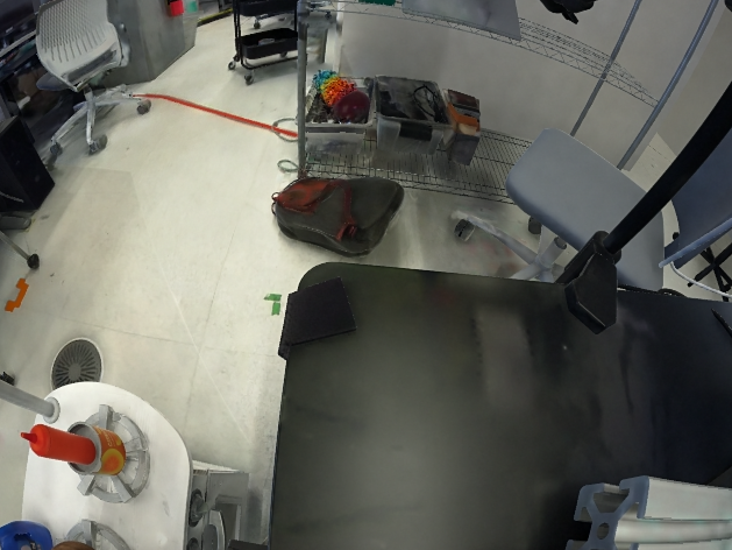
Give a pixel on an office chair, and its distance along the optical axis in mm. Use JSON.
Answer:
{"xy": [570, 205], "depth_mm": 657}

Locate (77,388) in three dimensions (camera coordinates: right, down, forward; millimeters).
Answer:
(-440, 174, 358)

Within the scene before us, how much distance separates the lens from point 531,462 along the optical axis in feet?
0.378

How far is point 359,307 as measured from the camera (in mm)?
149

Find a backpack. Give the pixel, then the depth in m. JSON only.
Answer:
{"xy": [343, 205], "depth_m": 0.981}

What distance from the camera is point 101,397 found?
1.186 feet

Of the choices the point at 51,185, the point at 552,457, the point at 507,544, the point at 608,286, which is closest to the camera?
the point at 507,544

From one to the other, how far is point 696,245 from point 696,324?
88mm

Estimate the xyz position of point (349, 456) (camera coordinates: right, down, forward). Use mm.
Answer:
(-6, 68, 113)

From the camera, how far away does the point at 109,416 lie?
1.101 feet

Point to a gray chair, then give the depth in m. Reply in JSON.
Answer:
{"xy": [93, 147], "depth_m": 1.255}

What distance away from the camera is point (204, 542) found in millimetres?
350

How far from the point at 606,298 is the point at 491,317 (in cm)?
7.7

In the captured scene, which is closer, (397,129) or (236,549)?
(236,549)

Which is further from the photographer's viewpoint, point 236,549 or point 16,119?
point 16,119

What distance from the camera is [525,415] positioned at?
0.416 feet

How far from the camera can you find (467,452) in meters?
0.117

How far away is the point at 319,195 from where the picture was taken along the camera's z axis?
1.031 metres

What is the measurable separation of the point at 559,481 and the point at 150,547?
46.8cm
